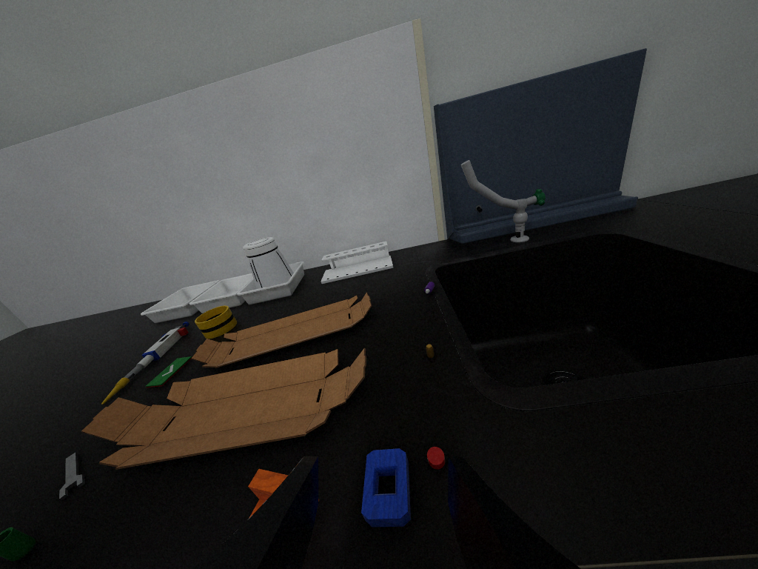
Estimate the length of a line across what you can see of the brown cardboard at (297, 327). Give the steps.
Real span ≈ 39.2 cm
Edge pixels: (191, 359), (370, 306)
Apparent span = √((370 − 191)² + (359 − 306)²) = 187 px
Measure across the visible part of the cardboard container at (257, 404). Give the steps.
Real span ≈ 40.2 cm
Edge pixels: (99, 437), (359, 384)
Apparent span = √((359 − 99)² + (437 − 384)²) = 265 px
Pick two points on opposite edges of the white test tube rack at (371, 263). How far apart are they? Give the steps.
Real span ≈ 21.3 cm
Edge pixels: (331, 267), (389, 254)
Apparent span = √((389 − 331)² + (267 − 254)²) = 59 px
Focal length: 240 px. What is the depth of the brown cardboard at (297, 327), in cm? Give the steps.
Depth = focal length × real span ÷ apparent span = 240 × 39.2 ÷ 187 = 50.3 cm
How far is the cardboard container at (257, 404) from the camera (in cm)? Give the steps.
Depth = focal length × real span ÷ apparent span = 240 × 40.2 ÷ 265 = 36.4 cm
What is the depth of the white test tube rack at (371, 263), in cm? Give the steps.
Depth = focal length × real span ÷ apparent span = 240 × 21.3 ÷ 59 = 86.6 cm
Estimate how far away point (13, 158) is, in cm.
80.2
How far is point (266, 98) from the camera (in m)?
0.723
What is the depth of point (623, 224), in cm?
68.6
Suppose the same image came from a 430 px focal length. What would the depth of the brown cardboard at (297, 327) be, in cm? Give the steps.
Depth = focal length × real span ÷ apparent span = 430 × 39.2 ÷ 187 = 90.1 cm
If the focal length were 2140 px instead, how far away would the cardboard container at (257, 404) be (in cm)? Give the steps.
Depth = focal length × real span ÷ apparent span = 2140 × 40.2 ÷ 265 = 324.6 cm
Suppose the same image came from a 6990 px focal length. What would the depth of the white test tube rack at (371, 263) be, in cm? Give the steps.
Depth = focal length × real span ÷ apparent span = 6990 × 21.3 ÷ 59 = 2523.5 cm
